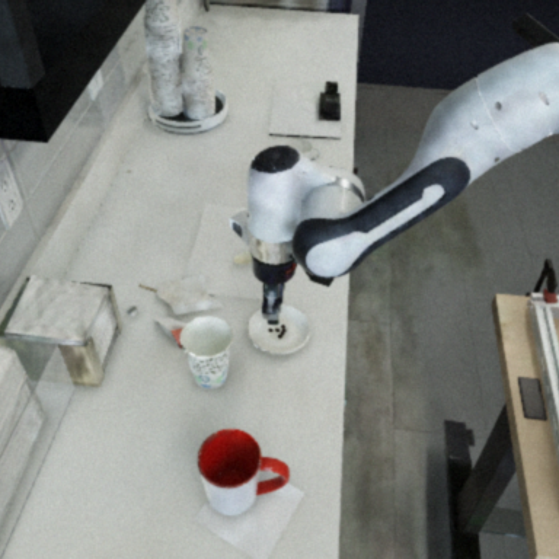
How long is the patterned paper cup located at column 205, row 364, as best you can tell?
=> 12.9 cm
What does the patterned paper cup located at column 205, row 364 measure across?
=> 7.2 cm
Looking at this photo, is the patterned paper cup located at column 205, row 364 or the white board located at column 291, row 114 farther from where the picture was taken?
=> The white board
